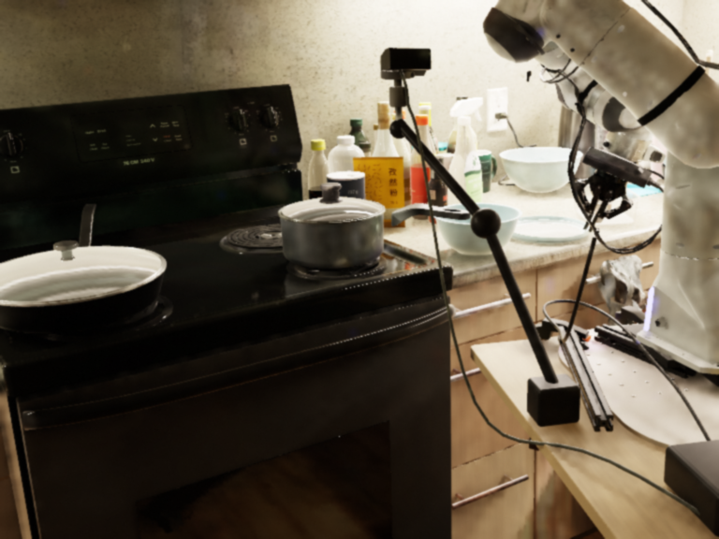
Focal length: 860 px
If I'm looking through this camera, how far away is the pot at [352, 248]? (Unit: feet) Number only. 4.9
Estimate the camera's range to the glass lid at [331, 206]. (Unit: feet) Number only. 5.0
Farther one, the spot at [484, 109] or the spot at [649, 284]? spot at [484, 109]
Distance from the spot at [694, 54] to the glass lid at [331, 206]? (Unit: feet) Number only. 2.1
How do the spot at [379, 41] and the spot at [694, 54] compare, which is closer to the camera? spot at [694, 54]
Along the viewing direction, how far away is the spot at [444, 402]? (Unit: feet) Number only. 5.2
